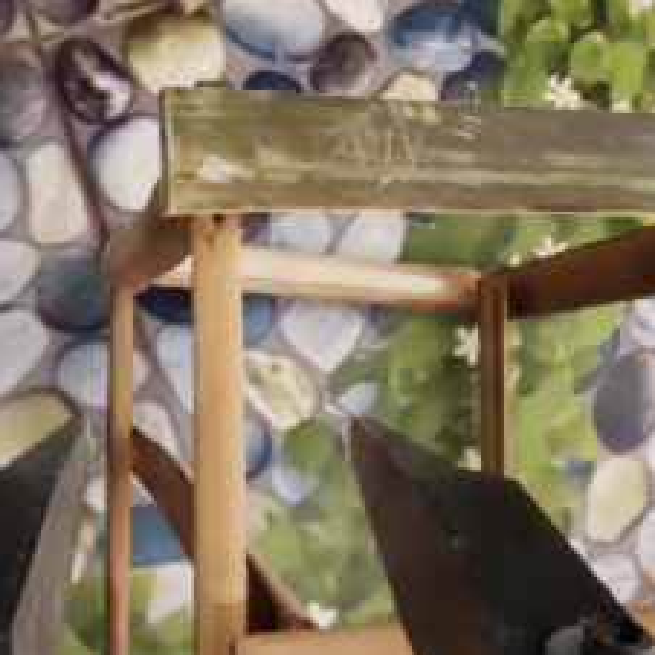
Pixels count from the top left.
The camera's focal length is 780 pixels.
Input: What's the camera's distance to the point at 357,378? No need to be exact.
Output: Around 42 cm.
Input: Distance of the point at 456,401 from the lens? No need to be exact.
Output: Around 45 cm.
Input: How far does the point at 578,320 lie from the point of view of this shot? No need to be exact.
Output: Around 48 cm.
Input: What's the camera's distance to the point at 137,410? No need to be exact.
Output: Around 37 cm.
